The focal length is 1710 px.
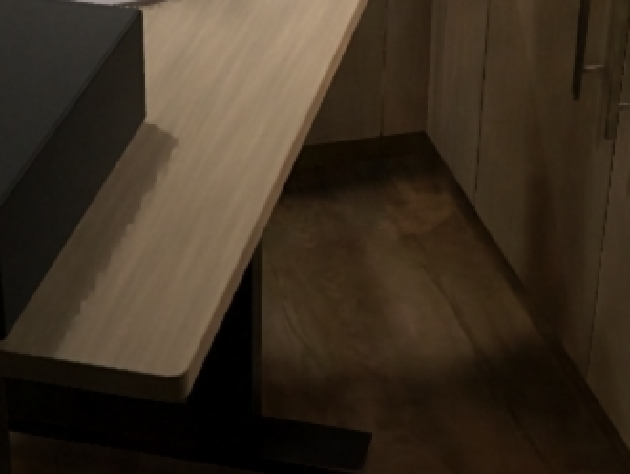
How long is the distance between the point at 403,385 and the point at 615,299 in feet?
1.26

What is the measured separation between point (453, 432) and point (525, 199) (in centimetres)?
31.9

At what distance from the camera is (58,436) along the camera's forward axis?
6.882 feet

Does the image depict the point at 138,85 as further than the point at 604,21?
No

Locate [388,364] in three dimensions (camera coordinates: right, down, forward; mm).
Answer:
(100, 171, 2332)

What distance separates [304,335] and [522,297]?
327 millimetres

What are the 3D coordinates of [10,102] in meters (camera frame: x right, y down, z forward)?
(-0.191, -0.084, 1.064)

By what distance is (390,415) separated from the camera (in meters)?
2.24

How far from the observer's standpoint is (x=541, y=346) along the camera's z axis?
2.37m

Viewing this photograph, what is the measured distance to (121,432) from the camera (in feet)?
6.82

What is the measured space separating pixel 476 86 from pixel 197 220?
4.321ft

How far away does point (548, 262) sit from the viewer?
221.3cm

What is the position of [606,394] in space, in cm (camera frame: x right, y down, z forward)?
(35.2, 19.0, 208.9)

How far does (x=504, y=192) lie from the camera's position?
2.34 meters

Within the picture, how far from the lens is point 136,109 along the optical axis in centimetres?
120.3

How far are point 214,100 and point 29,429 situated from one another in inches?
37.23

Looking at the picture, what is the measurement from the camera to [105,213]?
3.697 ft

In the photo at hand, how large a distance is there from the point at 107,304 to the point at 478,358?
4.453 feet

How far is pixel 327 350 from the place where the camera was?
235.4cm
